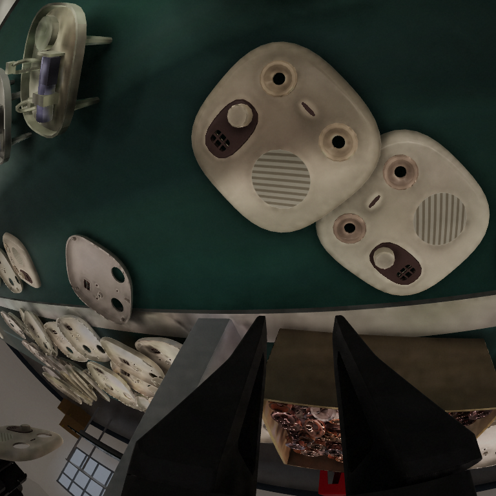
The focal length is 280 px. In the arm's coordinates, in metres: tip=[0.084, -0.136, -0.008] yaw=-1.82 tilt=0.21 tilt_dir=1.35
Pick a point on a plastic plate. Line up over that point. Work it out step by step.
Plastic plate: at (138, 365)
Where the gripper would land: (322, 233)
Offset right in the image ≈ -0.245 m
Offset up in the image ≈ -0.238 m
Image right, in the arm's axes = (cos(yaw), sin(yaw)) = (cos(-1.82), sin(-1.82)) = (-0.247, -0.969)
Image up, in the arm's axes = (-sin(yaw), cos(yaw)) = (0.969, -0.247)
Move = offset right × image right + offset up × image up = -0.245 × (-0.247, -0.969) + (-0.238) × (0.969, -0.247) = (-0.170, 0.296) m
New position = tip + move = (0.084, -0.136) + (-0.170, 0.296) = (-0.086, 0.160) m
Distance to move = √((-0.170)² + 0.296²) = 0.341 m
Lined up to begin with (within 0.02 m)? 0.341 ≥ 0.02, so no
